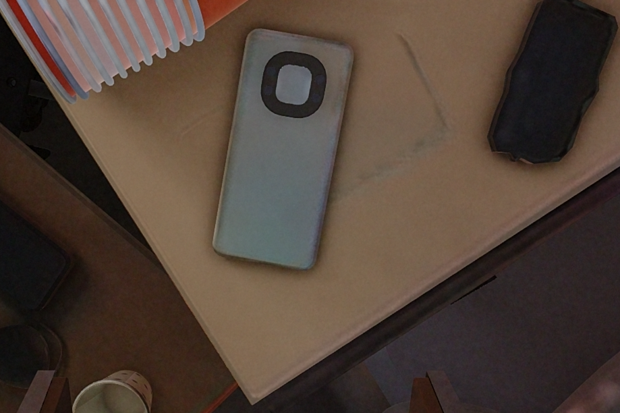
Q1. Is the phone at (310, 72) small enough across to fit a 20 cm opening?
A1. Yep.

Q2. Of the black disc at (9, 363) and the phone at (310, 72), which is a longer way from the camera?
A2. It's the black disc.

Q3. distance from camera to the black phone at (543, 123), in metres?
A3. It's 0.47 m away.

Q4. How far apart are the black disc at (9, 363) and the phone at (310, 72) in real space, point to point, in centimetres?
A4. 43 cm or so.

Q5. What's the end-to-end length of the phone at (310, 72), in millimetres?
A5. Around 161 mm long.

